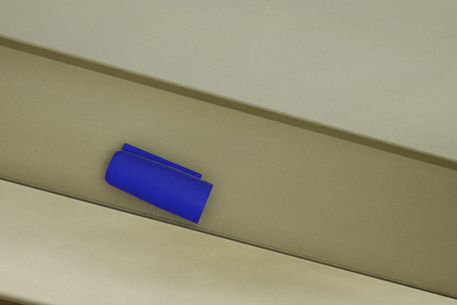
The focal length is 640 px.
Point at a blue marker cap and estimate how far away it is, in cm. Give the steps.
Pixel: (128, 170)
Opposite edges: (109, 161), (206, 201)
Size in pixels = sqrt((206 - 109)^2 + (201 - 161)^2) = 105 px
Actual size: about 3.6 cm
Depth = focal length * actual size / size in pixels = 640 * 3.6 / 105 = 21.9 cm
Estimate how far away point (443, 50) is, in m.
0.193
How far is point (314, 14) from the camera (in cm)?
19.0
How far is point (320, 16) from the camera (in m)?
0.191
